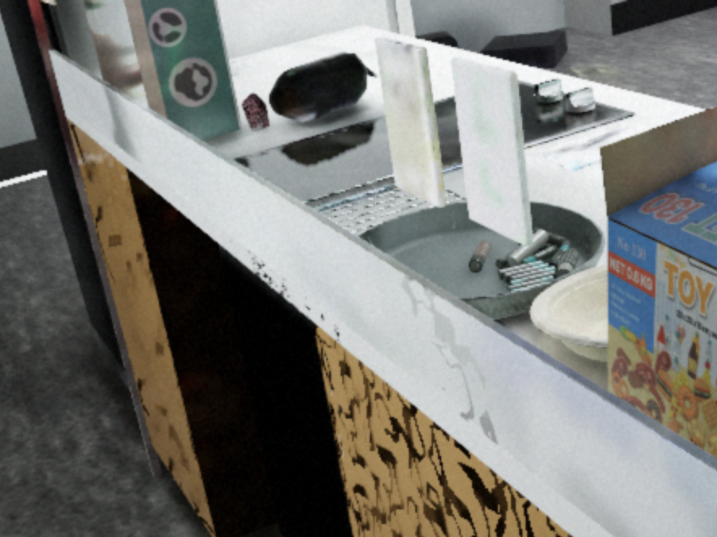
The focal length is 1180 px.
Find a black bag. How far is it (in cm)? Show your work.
Location: (334, 85)
Edges: (314, 60), (331, 111)
Size in the image = sqrt((331 - 314)**2 + (111 - 60)**2) = 54 px
Physical size ~ 8.4 cm
Depth = focal length * physical size / size in the image = 1180 * 8.4 / 54 = 183.6 cm
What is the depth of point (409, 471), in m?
1.080
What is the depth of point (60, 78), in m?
2.183
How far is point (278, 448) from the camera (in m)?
1.916
